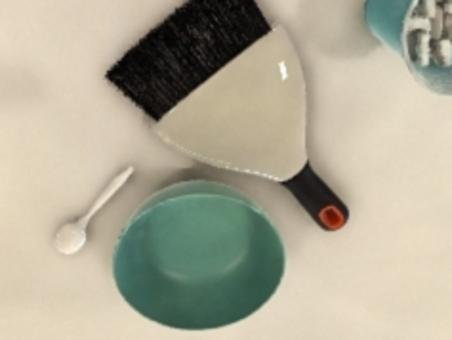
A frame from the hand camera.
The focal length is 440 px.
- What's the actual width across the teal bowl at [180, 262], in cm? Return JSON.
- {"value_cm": 17.1}
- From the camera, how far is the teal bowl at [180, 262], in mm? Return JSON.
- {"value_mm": 482}
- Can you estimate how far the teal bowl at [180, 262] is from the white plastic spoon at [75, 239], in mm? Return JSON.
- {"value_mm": 121}
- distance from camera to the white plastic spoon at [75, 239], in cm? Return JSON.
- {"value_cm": 42.3}
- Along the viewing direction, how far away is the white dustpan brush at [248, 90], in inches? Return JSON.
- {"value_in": 14.3}
